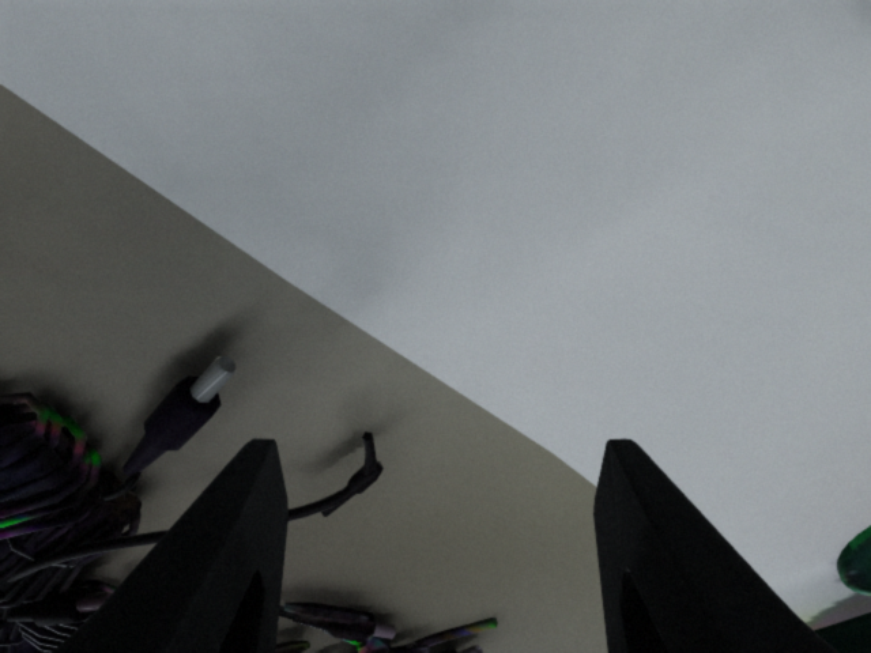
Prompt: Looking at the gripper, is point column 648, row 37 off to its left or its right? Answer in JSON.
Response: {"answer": "right"}

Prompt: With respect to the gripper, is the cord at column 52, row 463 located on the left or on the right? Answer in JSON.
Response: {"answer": "left"}

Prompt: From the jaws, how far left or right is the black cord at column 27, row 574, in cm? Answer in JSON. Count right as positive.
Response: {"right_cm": -11.8}

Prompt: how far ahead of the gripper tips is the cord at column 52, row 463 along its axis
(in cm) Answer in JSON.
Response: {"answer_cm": 5.7}

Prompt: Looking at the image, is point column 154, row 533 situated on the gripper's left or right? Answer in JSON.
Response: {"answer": "left"}

